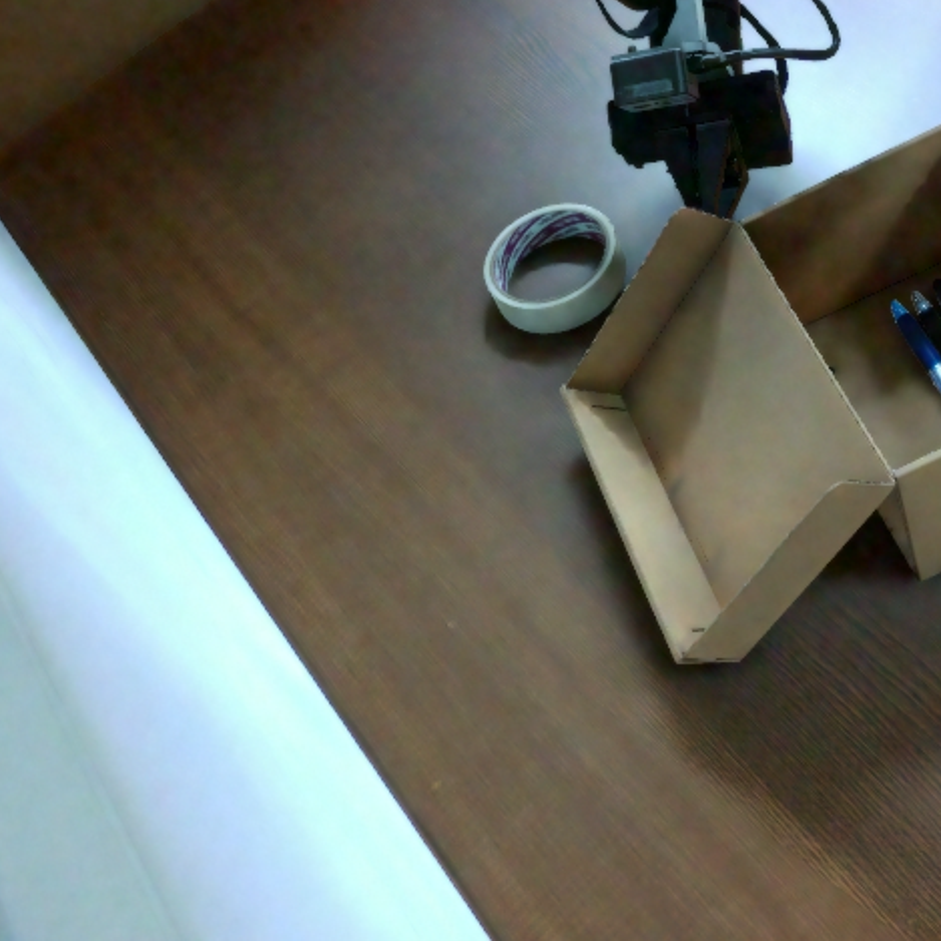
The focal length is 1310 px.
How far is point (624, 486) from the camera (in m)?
0.723
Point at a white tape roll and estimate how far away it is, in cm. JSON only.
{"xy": [544, 316], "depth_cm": 82.9}
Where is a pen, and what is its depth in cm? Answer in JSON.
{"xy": [929, 324], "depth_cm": 74.4}
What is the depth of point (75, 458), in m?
0.583
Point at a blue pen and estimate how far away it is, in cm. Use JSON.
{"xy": [915, 342], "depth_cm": 74.0}
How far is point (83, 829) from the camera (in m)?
0.294
